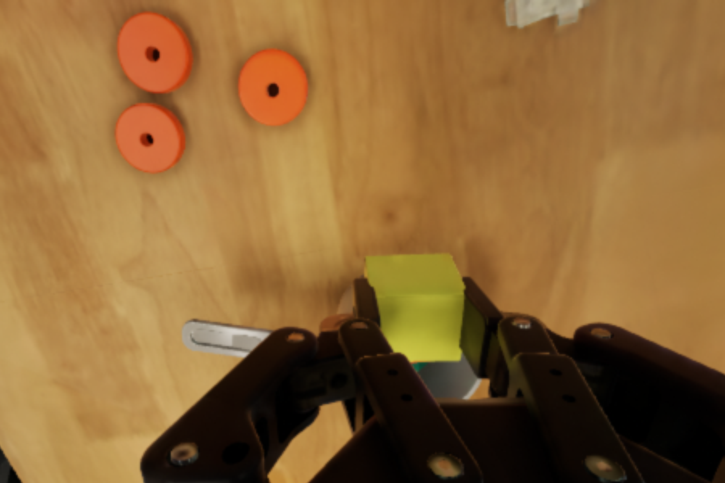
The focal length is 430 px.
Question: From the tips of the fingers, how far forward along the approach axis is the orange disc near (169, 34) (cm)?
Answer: 9.6 centimeters

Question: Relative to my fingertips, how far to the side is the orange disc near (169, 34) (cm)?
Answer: Left 11.5 centimeters

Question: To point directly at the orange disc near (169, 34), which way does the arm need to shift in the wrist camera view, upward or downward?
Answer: Up

